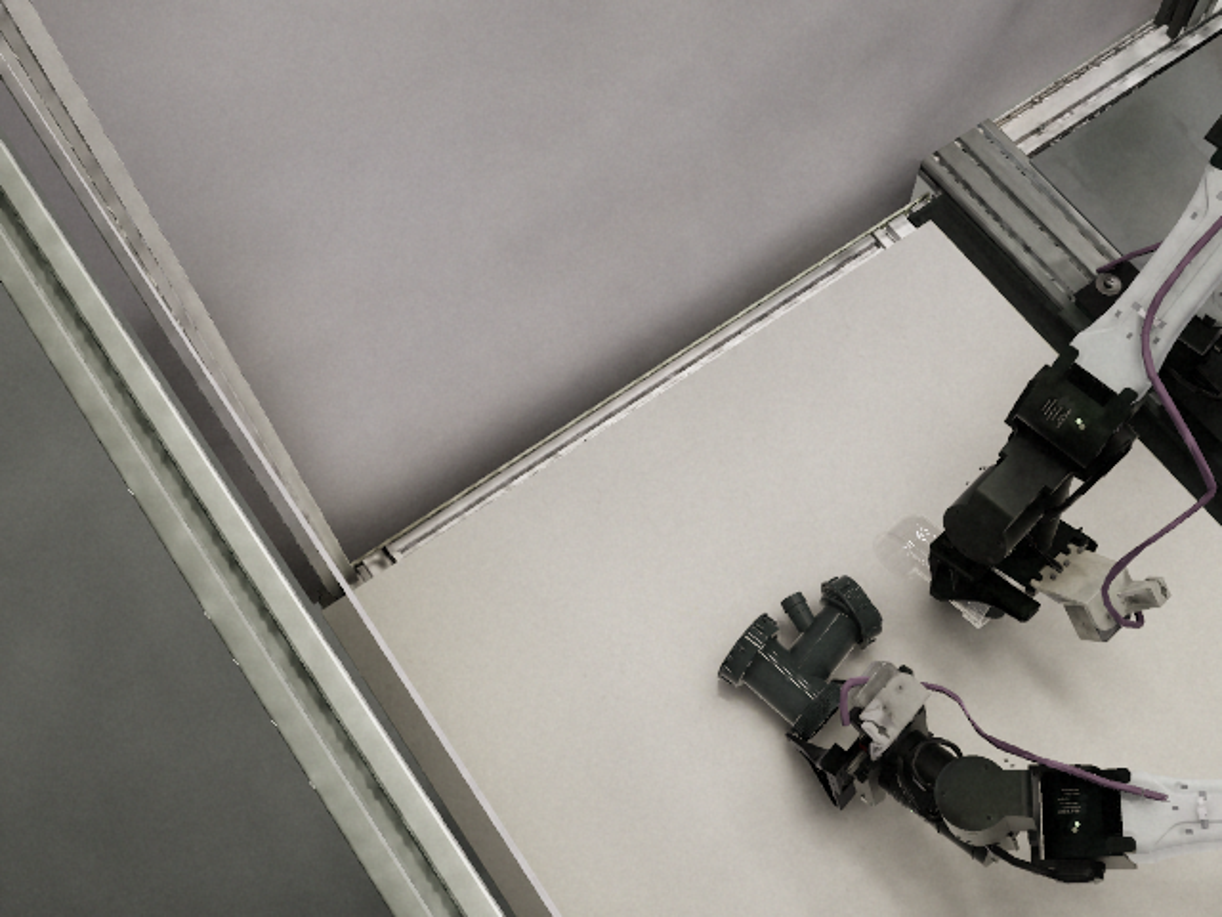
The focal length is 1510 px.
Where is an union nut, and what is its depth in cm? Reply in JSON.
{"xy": [852, 595], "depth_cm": 131.6}
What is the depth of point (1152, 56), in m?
1.623
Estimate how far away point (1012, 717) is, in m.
1.331
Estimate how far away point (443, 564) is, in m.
1.410
